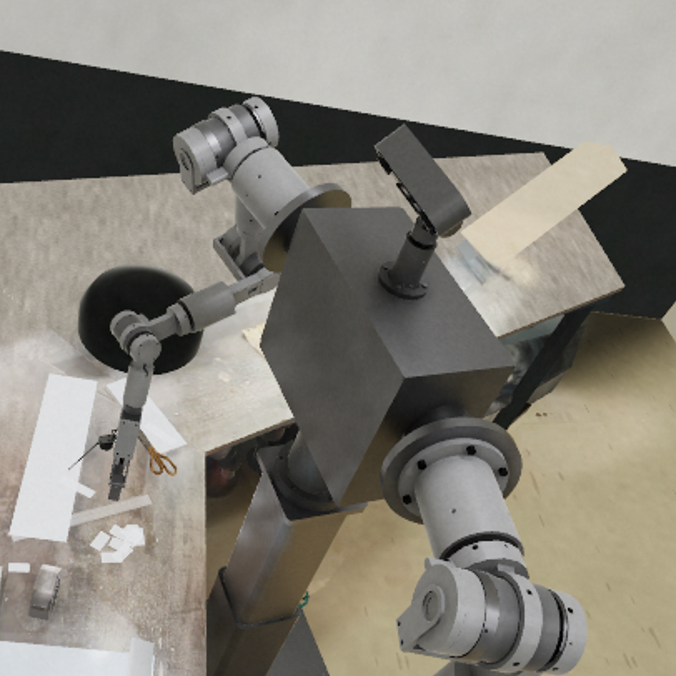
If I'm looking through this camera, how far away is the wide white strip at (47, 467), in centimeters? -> About 171 centimetres from the camera.
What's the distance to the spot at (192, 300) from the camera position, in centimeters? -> I'd estimate 155 centimetres.
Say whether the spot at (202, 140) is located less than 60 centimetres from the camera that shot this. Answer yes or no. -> no
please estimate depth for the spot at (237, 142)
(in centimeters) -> The depth is 129 centimetres.
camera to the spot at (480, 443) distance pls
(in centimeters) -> About 93 centimetres.
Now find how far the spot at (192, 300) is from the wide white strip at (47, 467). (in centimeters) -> Close to 53 centimetres.
